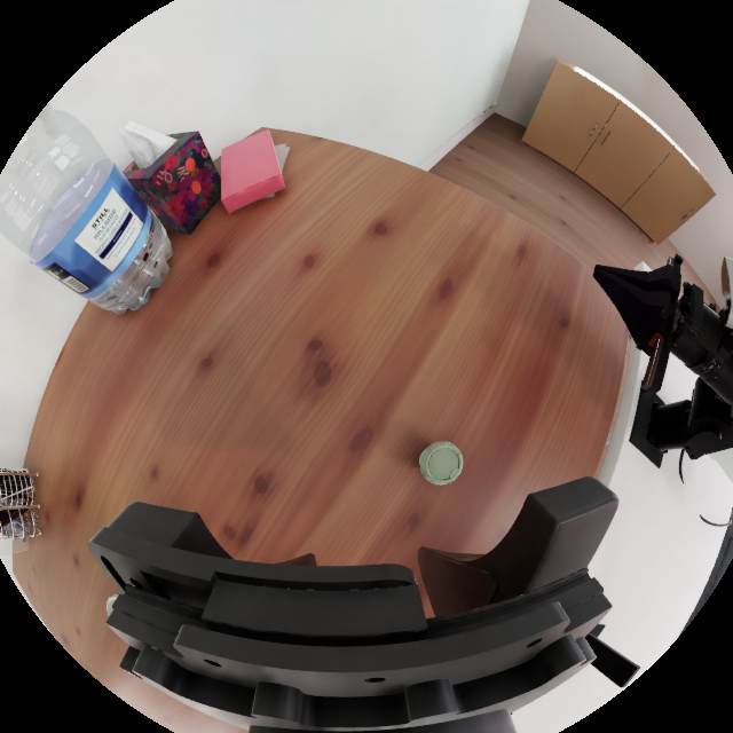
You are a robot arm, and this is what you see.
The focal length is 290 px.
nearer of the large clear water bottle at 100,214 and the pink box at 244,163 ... The large clear water bottle.
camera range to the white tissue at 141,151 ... 20 cm.
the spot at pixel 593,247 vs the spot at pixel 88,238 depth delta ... 108 cm.
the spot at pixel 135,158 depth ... 20 cm.
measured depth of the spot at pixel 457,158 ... 137 cm.
